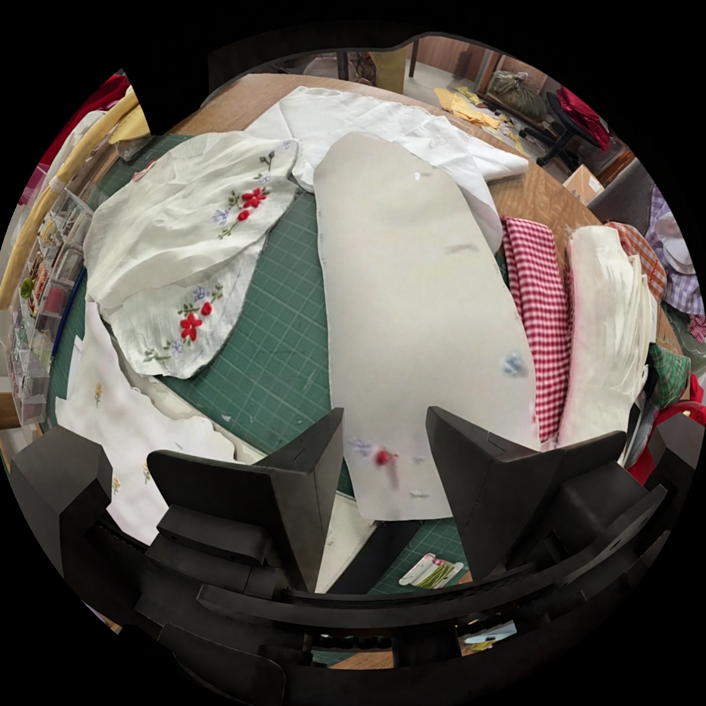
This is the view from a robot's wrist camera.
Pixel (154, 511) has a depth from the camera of 14 cm.
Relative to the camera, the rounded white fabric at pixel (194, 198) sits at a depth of 15 cm.
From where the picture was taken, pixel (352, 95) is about 16 cm away.
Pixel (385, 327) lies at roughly 14 cm from the camera.
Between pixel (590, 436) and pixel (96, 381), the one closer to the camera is pixel (590, 436).
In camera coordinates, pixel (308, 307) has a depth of 15 cm.
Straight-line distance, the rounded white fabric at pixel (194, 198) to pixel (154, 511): 27 cm.
